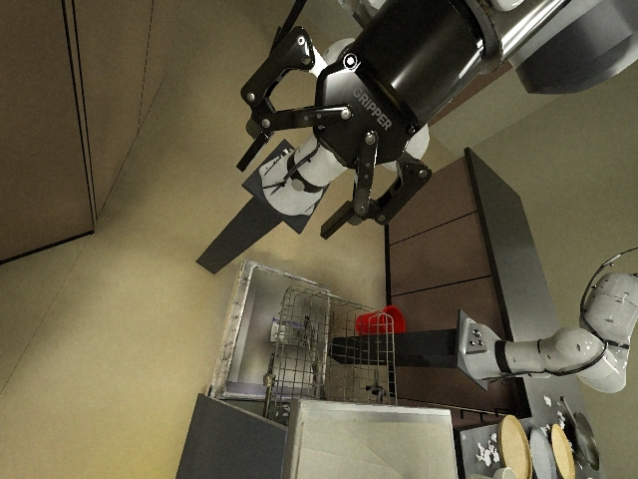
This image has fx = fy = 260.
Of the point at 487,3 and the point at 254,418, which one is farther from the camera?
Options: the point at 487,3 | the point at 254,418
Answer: the point at 254,418
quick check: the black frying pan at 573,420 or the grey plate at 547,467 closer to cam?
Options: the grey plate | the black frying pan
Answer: the grey plate
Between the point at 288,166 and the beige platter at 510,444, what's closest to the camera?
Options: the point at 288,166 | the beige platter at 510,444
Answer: the point at 288,166
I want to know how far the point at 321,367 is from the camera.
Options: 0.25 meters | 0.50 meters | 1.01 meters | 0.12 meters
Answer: 1.01 meters
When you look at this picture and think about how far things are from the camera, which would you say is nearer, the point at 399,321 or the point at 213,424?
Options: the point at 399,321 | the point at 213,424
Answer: the point at 213,424
